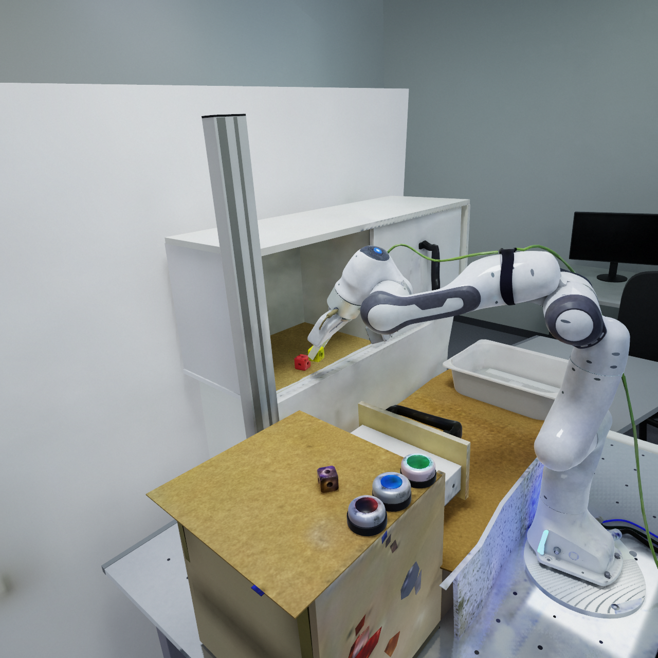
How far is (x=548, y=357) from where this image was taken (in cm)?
178.3

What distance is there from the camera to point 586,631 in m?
1.138

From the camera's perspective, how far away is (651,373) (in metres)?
2.228

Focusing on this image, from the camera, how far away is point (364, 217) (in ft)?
4.997

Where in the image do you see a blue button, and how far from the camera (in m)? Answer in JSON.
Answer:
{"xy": [398, 500], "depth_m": 0.909}

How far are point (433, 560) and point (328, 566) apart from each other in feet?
1.136

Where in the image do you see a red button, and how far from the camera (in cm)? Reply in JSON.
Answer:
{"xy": [357, 523], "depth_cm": 86.5}

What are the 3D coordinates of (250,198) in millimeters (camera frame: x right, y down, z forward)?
(-163, -272, 1062)

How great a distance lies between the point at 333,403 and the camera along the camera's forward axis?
146.1cm

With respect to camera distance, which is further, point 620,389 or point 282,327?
point 620,389

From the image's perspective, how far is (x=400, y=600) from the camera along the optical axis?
98.1cm

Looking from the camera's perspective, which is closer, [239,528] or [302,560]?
[302,560]

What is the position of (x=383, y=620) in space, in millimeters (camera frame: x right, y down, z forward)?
(100, 538, 944)

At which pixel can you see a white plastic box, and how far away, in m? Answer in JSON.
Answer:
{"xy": [518, 378], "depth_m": 1.851}

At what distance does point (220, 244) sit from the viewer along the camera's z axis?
107.4cm

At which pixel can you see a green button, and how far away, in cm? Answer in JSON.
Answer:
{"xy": [419, 476], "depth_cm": 96.3}

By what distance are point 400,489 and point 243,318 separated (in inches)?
19.09

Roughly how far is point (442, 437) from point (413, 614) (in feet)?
1.253

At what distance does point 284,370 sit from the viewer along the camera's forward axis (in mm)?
1459

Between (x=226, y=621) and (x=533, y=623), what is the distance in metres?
0.690

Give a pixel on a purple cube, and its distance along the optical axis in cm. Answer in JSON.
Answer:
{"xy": [327, 485], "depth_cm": 97.5}
